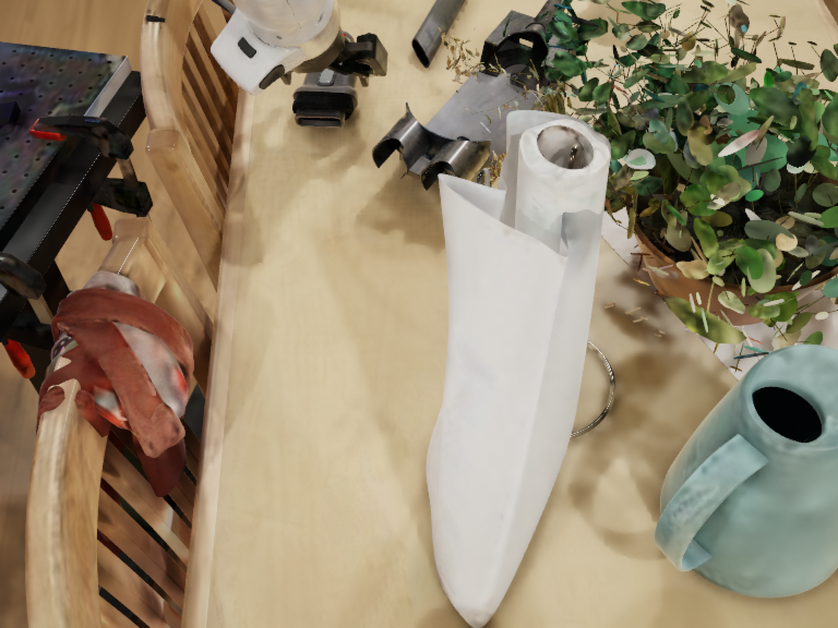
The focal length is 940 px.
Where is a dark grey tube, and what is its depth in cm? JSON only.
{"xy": [443, 19], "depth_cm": 118.3}
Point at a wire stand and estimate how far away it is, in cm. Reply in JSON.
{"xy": [611, 401], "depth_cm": 82.1}
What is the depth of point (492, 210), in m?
0.64
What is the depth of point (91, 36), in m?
2.52
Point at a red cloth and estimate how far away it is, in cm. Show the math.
Position in the image: (102, 342)
Opposite edges: (46, 369), (187, 393)
Apparent size = √((187 - 46)² + (393 - 369)²) = 143 px
Physical size ≈ 11.2 cm
Depth = focal length · physical size / apparent size = 940 · 11.2 / 143 = 73.6 cm
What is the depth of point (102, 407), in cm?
73.8
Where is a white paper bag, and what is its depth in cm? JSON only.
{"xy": [536, 270], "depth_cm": 61.5}
